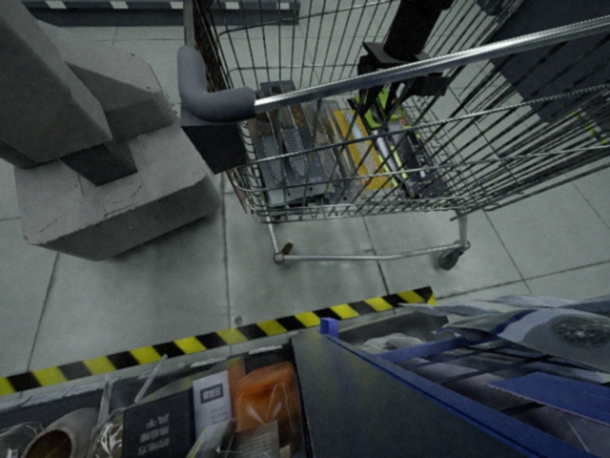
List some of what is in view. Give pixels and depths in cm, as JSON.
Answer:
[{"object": "blue strip", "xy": [590, 406], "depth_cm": 9.6}]

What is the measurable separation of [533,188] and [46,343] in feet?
7.059

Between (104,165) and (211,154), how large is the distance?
2.116ft

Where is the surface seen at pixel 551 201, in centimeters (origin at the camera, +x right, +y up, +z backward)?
(125.9, 13.9, -105.2)

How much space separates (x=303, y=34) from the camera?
1466 mm

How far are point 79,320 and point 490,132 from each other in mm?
2126

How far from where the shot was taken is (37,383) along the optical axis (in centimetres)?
62.5

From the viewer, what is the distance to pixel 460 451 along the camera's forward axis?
3.57 inches

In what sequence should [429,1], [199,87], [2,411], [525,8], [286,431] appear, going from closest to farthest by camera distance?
[199,87], [429,1], [286,431], [525,8], [2,411]

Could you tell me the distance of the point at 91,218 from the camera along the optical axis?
584 mm

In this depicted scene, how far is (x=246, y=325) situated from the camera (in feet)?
2.389

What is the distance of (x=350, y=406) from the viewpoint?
0.150 metres

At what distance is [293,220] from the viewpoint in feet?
1.186

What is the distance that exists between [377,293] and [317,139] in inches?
24.88

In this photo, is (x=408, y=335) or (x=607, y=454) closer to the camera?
(x=607, y=454)

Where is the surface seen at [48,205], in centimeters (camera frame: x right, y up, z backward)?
(-73.4, 6.7, -58.8)

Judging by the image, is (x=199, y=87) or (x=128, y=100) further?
(x=128, y=100)

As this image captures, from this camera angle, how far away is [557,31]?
132 millimetres
